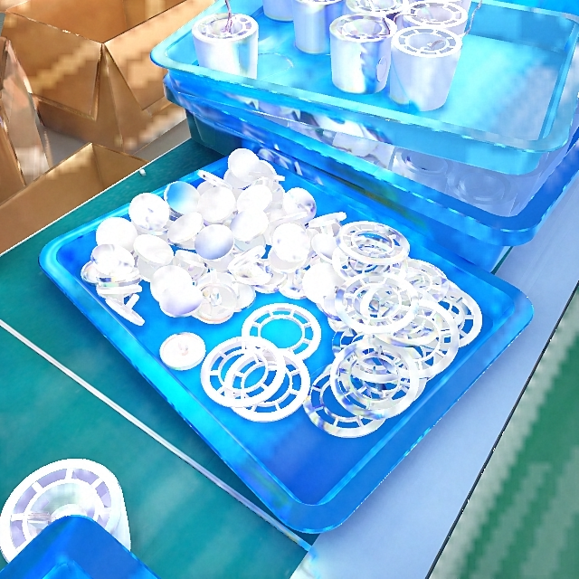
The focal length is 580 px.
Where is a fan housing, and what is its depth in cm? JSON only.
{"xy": [413, 65], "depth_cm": 48.2}
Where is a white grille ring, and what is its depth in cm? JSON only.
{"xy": [368, 330], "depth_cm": 39.3}
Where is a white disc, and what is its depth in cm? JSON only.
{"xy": [112, 255], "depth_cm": 44.4}
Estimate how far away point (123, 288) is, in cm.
43.5
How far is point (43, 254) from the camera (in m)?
0.460
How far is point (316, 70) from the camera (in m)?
0.567
